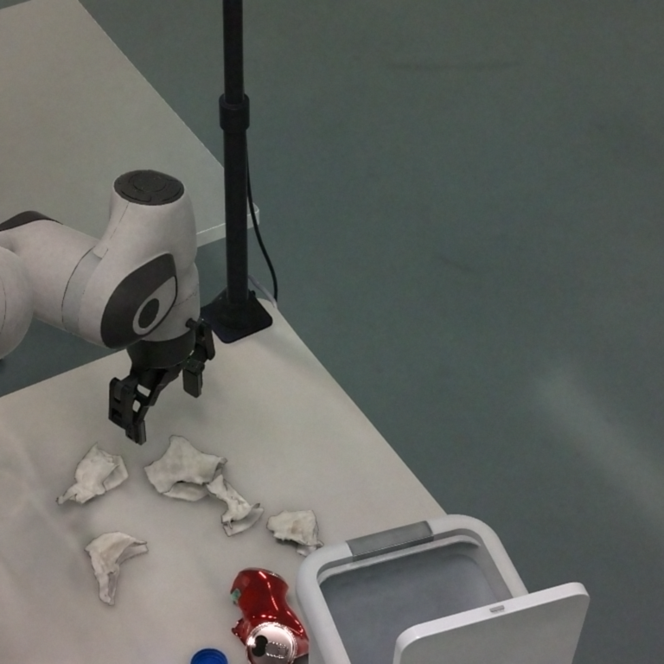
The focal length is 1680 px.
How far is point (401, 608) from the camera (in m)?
1.566
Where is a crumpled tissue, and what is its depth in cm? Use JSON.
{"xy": [109, 468], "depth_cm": 194.2}
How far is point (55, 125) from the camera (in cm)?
241.8
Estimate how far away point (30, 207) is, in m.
2.292
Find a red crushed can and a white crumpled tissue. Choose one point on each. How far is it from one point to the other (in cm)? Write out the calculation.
Red crushed can: at (266, 607), depth ≈ 179.8 cm
White crumpled tissue: at (162, 469), depth ≈ 195.6 cm
Offset in the image plane ≈ 18.5 cm
Depth offset = 195.6 - 179.8 = 15.8 cm
Distance = √(offset in the image plane² + depth offset²) = √(18.5² + 15.8²) = 24.3 cm
